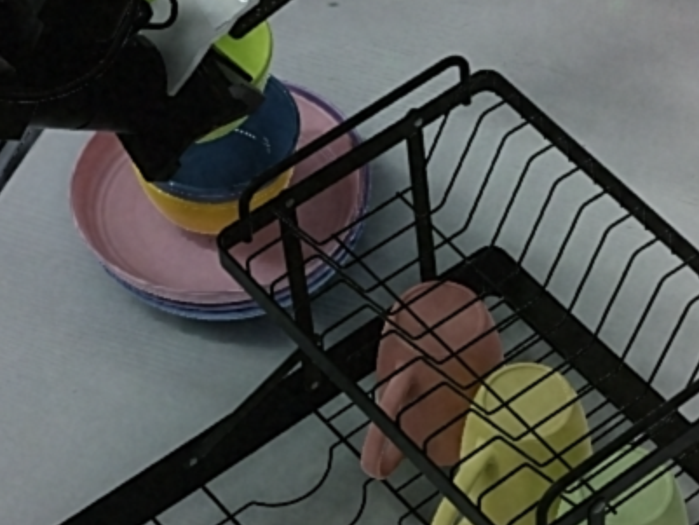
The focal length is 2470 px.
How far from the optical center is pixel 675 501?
140.6 cm

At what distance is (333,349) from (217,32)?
0.237 metres

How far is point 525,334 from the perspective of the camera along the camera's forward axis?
164.0 centimetres

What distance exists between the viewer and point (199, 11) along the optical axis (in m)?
1.431

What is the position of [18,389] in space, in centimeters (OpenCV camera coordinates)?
(-21.9, 8.4, 163.6)

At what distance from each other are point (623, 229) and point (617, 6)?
0.210m

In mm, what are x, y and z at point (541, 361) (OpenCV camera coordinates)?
(127, 66, 1625)

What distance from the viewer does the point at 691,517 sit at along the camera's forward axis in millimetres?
1546

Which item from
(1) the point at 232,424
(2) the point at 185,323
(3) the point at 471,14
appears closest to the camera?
(1) the point at 232,424

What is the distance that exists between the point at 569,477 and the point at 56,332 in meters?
0.525

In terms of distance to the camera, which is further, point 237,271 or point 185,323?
point 185,323

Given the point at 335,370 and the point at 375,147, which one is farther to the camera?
the point at 375,147

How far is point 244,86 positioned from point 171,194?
0.480ft

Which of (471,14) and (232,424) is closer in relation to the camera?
(232,424)

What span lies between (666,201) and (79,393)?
42.4cm

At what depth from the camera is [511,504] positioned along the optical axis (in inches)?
57.86

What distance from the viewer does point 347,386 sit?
132.2cm

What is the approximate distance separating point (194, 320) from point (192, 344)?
0.066 feet

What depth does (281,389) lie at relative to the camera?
1543 mm

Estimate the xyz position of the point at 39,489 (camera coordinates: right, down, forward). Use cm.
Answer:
(-19.9, 14.6, 158.7)

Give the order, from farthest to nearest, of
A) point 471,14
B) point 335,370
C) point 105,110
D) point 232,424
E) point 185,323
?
point 471,14 → point 185,323 → point 232,424 → point 105,110 → point 335,370

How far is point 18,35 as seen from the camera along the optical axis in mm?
1352

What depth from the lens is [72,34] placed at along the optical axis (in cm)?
136.3
